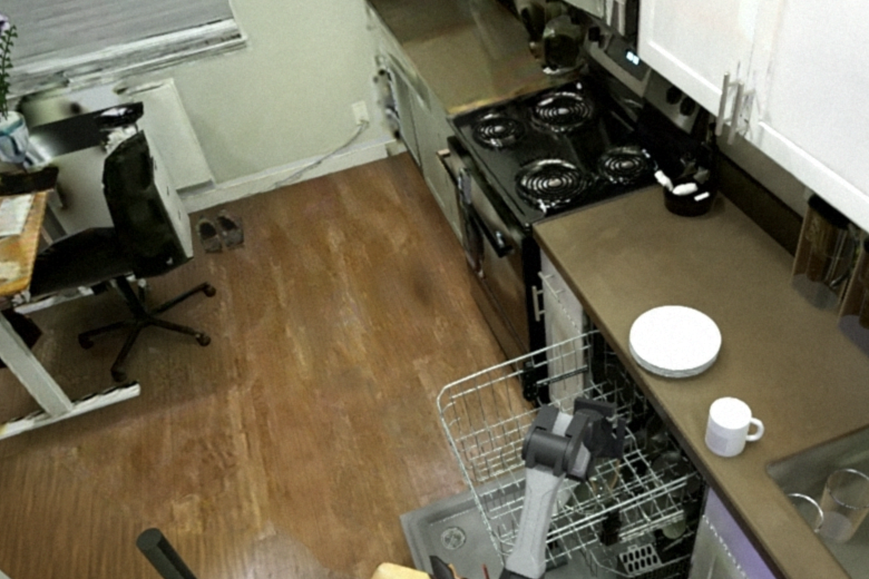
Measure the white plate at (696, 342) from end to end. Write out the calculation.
Actual size ≈ 20.4 cm
Edges: (630, 337), (720, 337)
Size in pixels = 720 − 630 = 90 px
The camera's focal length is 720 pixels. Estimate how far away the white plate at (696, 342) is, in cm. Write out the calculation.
Distance = focal length × actual size / size in pixels = 720 × 20.4 / 90 = 163.2 cm
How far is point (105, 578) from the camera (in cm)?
247.6
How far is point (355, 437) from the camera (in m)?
2.79
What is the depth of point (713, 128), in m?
2.02
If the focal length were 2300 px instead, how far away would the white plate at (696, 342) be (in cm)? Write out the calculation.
Distance = focal length × actual size / size in pixels = 2300 × 20.4 / 90 = 521.3 cm
